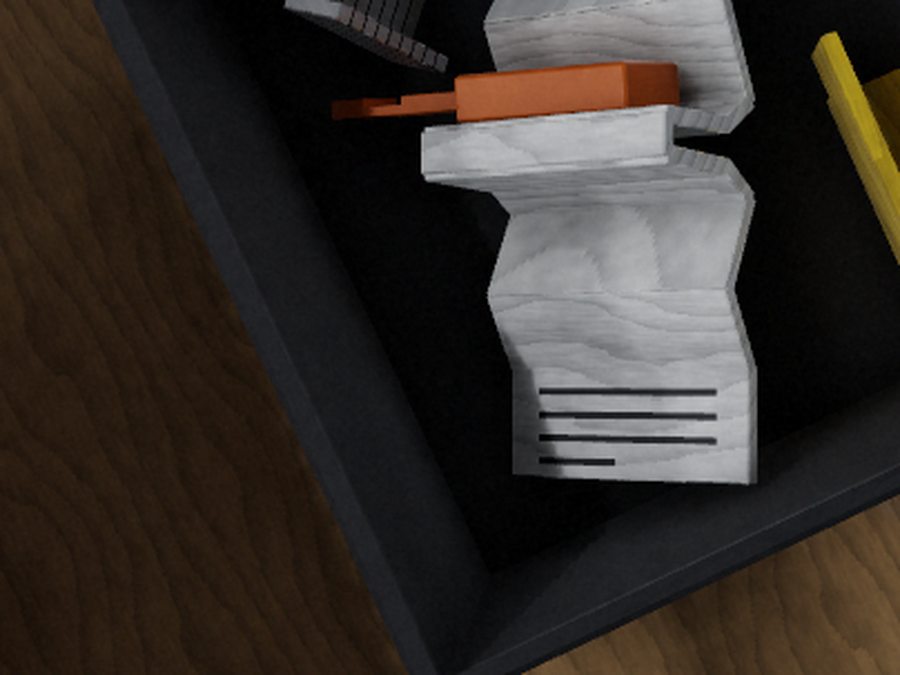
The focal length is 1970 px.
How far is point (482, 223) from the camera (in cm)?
35.1
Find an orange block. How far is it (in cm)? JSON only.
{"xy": [593, 87], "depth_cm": 31.2}
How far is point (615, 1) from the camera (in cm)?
32.7
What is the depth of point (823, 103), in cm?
35.0
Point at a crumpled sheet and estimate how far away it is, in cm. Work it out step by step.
Pixel: (660, 368)
Endpoints: (421, 157), (723, 156)
Size in the image = √((723 - 421)² + (157 - 156)²) = 302 px
Real size ≈ 5.1 cm
Distance = focal length × real size / size in the image = 1970 × 5.1 / 302 = 33.3 cm
